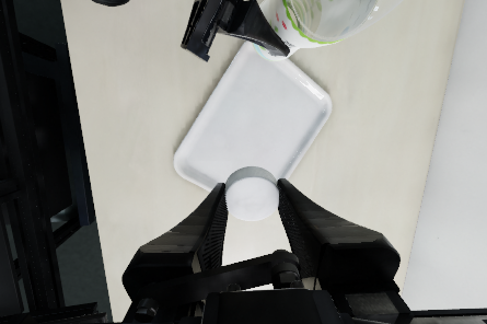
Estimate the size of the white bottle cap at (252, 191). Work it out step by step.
Real size ≈ 4.1 cm
Endpoints: (252, 166), (252, 220)
Size in pixels = 220 − 166 = 54 px
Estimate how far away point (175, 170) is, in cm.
27.5
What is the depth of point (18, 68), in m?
0.252
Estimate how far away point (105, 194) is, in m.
0.271
